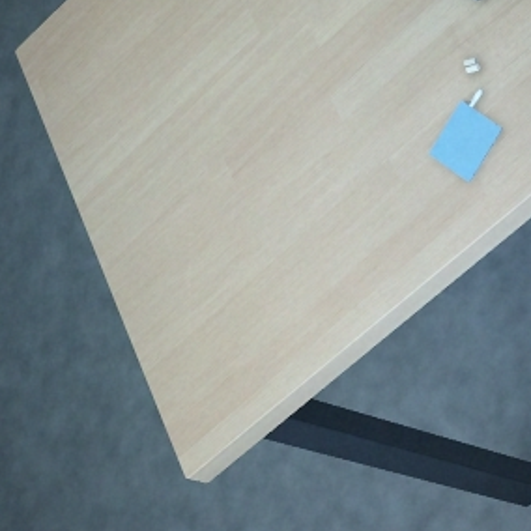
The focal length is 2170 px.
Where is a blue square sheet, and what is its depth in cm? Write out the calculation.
Pixel: (468, 141)
Edge pixels: (449, 168), (482, 114)
Apparent size = √((482 − 449)² + (168 − 114)²) = 63 px
True size ≈ 7.6 cm
Depth = focal length × true size ÷ apparent size = 2170 × 7.6 ÷ 63 = 261.8 cm
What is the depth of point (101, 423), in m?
3.924
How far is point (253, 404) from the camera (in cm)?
271.8
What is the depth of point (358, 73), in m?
2.740
